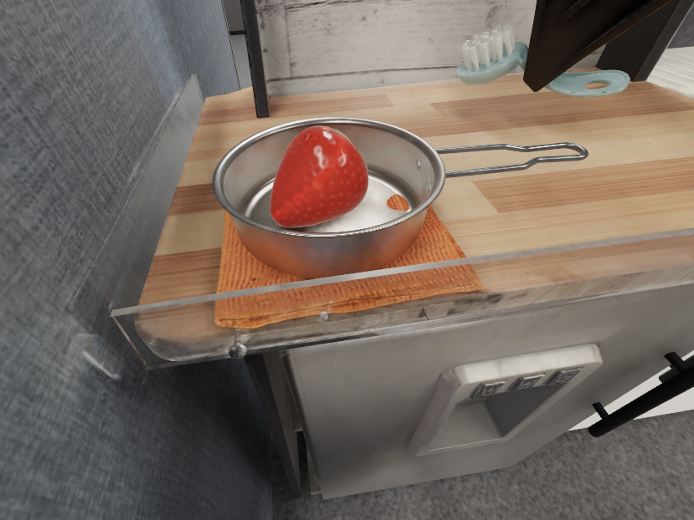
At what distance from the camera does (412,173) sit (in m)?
0.163

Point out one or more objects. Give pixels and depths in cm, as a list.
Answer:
- red strawberry (321,186): 12.9 cm
- light blue brush (485,65): 21.8 cm

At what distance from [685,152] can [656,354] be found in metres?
0.167

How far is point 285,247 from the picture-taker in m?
0.115

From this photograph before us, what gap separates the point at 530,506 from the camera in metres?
0.579

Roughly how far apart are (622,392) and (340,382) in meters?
0.323

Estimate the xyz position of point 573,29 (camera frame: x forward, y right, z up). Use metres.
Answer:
(0.184, 0.121, 0.125)

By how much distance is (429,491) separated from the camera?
0.586 metres

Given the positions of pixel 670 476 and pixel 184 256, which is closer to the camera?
pixel 184 256

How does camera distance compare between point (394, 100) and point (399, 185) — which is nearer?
point (399, 185)

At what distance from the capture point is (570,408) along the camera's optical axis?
0.369m

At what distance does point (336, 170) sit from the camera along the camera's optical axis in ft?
0.418

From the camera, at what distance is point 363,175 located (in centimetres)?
13.6

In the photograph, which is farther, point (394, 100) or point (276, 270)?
point (394, 100)

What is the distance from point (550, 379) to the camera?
0.824 ft

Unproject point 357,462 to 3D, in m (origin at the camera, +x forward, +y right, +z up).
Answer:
(0.394, 0.009, -0.247)

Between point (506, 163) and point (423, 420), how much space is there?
0.233 metres

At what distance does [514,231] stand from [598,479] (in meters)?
0.708
